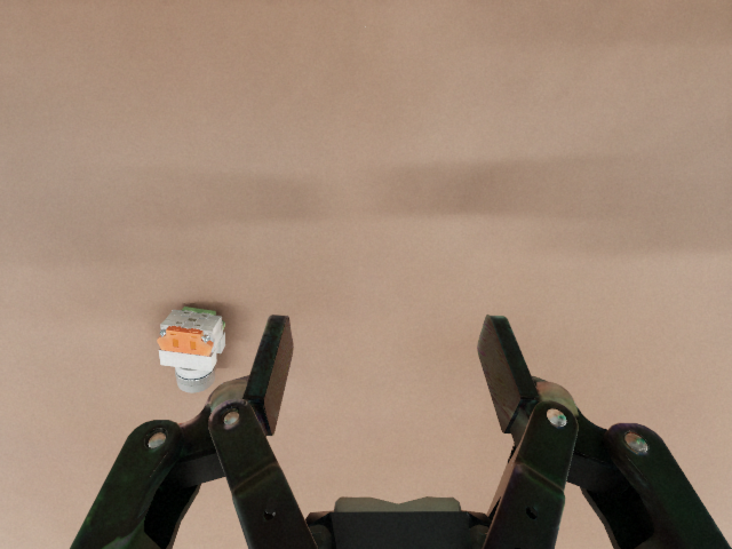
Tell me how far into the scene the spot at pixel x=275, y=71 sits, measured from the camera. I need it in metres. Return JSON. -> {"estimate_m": 0.191}
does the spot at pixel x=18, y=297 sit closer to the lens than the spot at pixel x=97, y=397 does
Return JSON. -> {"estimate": true}
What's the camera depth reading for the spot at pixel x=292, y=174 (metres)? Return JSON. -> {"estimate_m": 0.217}
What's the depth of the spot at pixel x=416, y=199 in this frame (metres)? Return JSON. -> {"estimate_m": 0.225}
